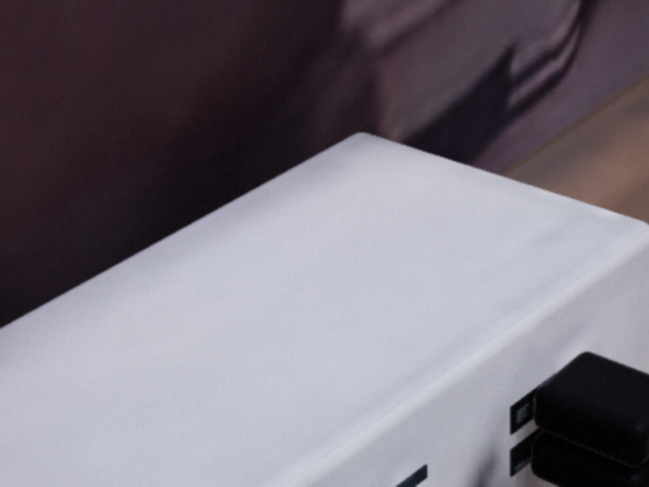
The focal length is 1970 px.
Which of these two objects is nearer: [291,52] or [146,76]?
[146,76]

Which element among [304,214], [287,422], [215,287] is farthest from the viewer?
[304,214]

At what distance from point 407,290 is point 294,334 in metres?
0.02

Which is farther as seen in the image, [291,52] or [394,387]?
[291,52]

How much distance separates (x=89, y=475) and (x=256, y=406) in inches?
1.16

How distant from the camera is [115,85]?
34.4 cm

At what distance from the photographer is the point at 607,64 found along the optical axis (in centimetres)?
49.8

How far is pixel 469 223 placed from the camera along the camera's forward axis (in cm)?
35.4

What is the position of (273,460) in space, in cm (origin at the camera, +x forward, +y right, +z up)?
(29.2, -0.8, -3.2)

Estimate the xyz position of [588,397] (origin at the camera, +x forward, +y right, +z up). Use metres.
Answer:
(0.326, 0.044, -0.025)

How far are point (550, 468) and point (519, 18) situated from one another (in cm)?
14.6

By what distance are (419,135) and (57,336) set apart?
0.407 feet

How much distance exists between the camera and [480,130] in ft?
1.48

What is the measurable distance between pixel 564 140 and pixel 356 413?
0.20m

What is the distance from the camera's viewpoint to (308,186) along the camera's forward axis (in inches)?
14.59

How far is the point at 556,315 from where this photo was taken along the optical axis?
332 millimetres

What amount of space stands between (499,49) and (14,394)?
0.17 metres

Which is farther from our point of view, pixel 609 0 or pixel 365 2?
pixel 609 0

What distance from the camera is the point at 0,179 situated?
0.33 meters

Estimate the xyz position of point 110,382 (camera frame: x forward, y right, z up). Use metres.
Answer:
(0.313, -0.034, -0.022)

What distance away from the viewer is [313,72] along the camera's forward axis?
38.5cm

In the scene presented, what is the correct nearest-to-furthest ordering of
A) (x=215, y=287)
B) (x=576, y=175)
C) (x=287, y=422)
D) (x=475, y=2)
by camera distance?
(x=287, y=422) < (x=215, y=287) < (x=475, y=2) < (x=576, y=175)

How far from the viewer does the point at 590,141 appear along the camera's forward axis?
1.585 feet
